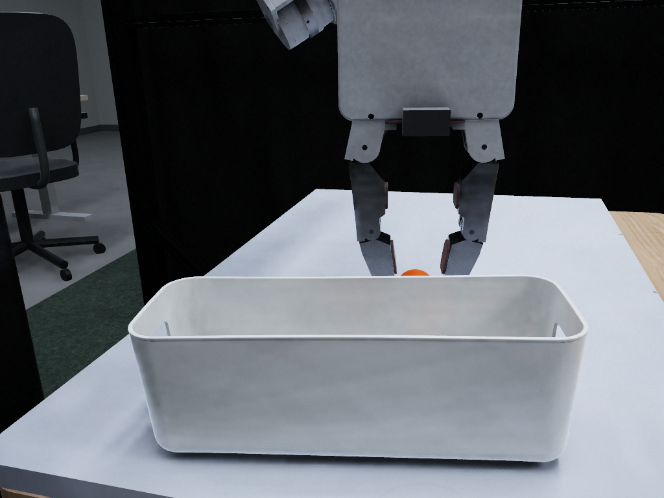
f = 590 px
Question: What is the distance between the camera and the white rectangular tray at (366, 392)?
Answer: 0.357 m

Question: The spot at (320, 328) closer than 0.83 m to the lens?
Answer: yes

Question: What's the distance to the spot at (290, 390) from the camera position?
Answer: 0.360 m

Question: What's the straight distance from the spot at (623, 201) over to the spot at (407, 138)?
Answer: 0.671 m

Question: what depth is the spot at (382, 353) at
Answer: 0.347 m

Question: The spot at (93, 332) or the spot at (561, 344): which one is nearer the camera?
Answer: the spot at (561, 344)

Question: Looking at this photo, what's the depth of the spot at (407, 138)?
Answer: 1.872 m

